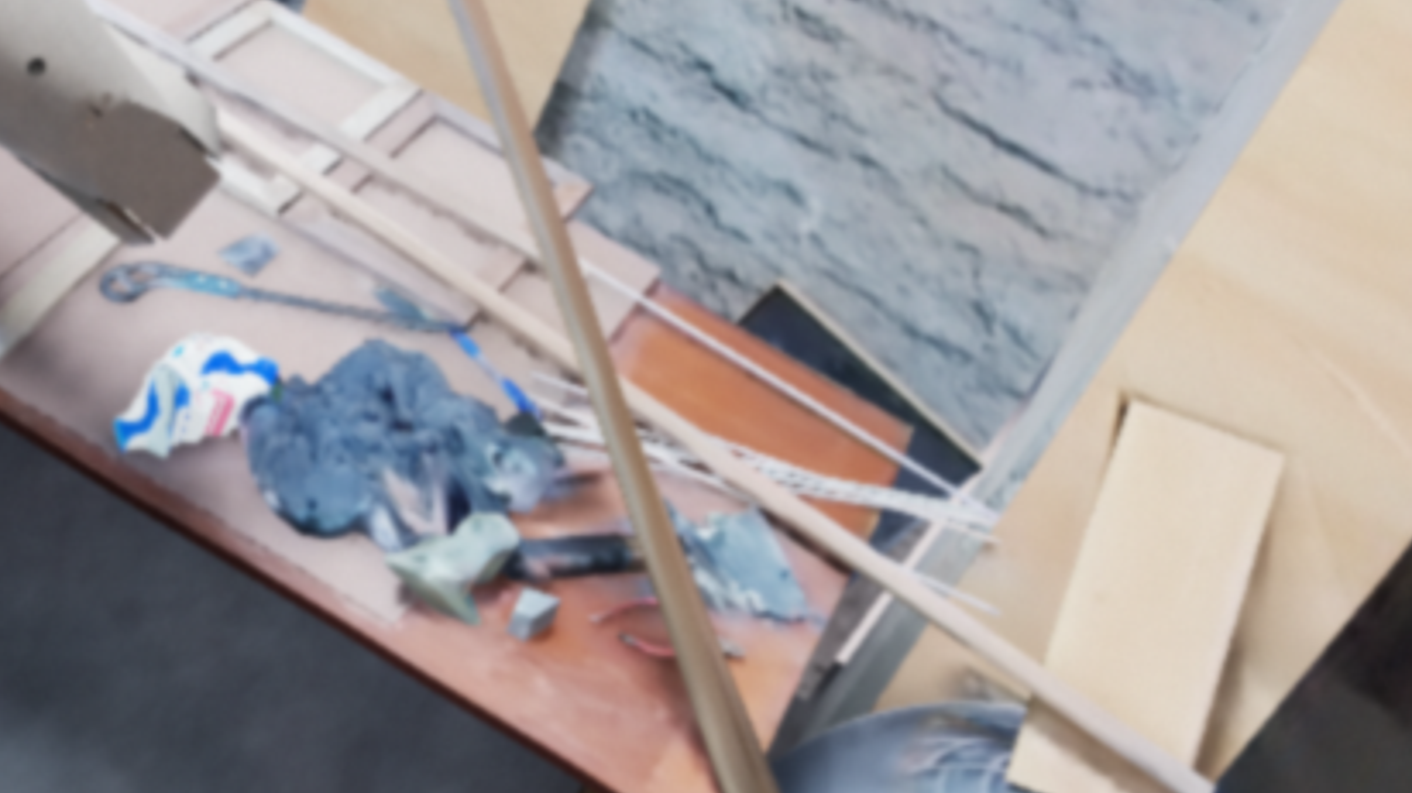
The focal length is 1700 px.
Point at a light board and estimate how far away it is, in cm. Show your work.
Pixel: (1104, 640)
Endpoints: (1079, 555), (1240, 609)
Span in the image = sqrt((1240 - 1079)**2 + (609 - 555)**2) = 170 px
Physical span ~ 15.9 cm
Distance from the camera = focal length * physical span / span in the image = 1700 * 15.9 / 170 = 159.0 cm
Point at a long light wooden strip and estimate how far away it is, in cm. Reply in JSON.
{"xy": [1015, 671], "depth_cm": 155.8}
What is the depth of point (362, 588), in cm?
135.8
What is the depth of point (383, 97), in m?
1.83
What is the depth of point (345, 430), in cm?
141.6
